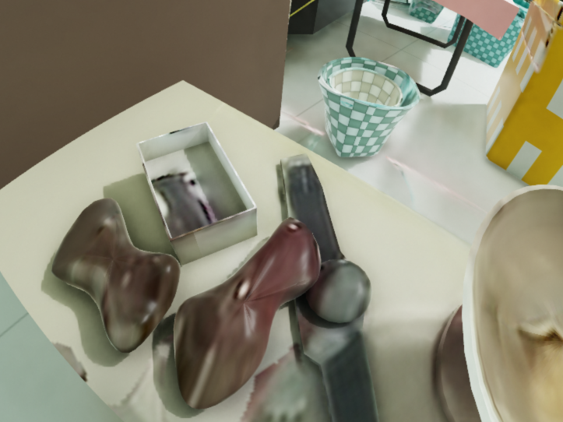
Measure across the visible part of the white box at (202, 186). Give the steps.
True span ≈ 5.3 cm
Endpoints: (156, 205), (236, 173)
Apparent span = sqrt((236 - 156)^2 + (205 - 173)^2) = 86 px
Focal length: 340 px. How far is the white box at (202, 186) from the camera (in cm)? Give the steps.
Distance = focal length * true span / apparent span = 340 * 5.3 / 86 = 21.0 cm
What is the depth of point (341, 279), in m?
0.178
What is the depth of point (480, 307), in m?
0.116
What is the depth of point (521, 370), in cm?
11.1
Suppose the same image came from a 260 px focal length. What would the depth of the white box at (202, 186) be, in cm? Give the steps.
Distance = focal length * true span / apparent span = 260 * 5.3 / 86 = 16.0 cm
